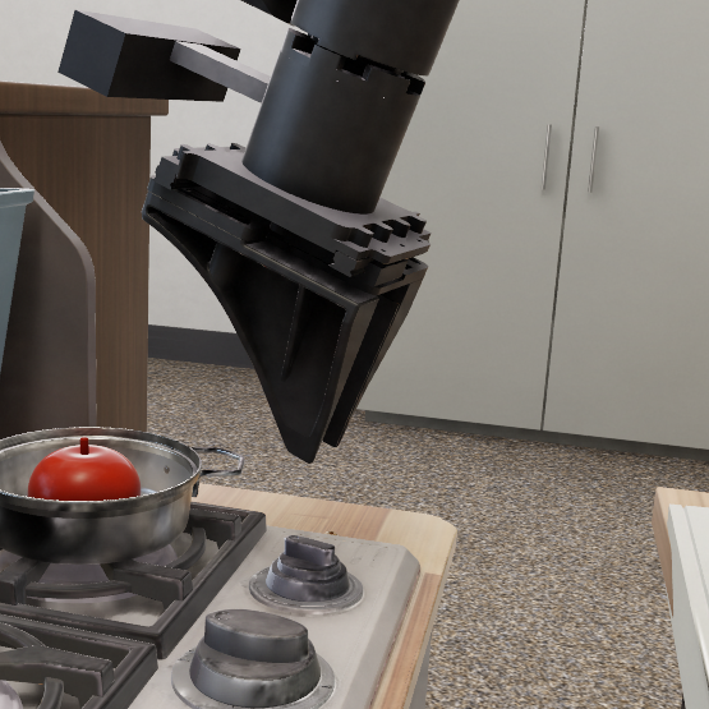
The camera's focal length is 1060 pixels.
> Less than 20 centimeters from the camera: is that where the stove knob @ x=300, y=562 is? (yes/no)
No
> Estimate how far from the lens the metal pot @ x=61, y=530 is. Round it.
I'd estimate 41 centimeters.
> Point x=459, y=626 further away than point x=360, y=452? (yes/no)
No
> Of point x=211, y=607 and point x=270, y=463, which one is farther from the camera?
Point x=270, y=463 is the more distant one.
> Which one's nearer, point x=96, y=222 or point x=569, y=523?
Closer: point x=96, y=222
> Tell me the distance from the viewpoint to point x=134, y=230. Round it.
The camera is 115 centimeters from point x=134, y=230.
